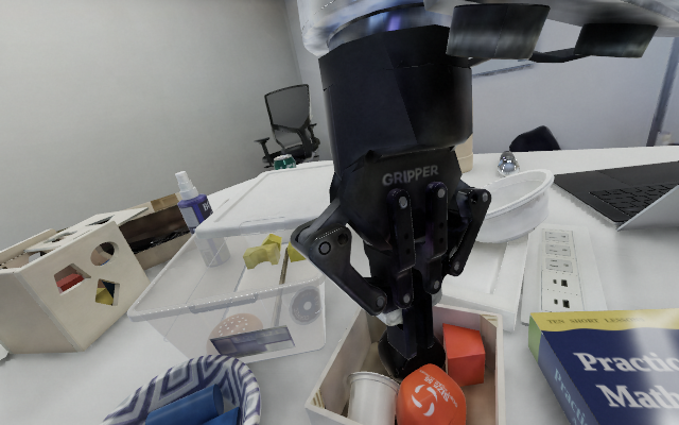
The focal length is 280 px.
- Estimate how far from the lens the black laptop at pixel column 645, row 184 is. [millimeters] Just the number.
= 504
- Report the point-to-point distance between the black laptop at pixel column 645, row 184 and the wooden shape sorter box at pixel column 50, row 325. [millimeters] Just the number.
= 978
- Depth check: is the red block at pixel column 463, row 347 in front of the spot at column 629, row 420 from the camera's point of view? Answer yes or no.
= no
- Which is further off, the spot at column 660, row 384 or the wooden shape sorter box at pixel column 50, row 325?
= wooden shape sorter box at pixel column 50, row 325
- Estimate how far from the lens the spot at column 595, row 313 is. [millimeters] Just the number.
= 254
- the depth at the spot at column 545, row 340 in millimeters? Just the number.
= 242
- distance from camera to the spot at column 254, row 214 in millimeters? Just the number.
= 416
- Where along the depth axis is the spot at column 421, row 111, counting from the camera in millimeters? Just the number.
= 113
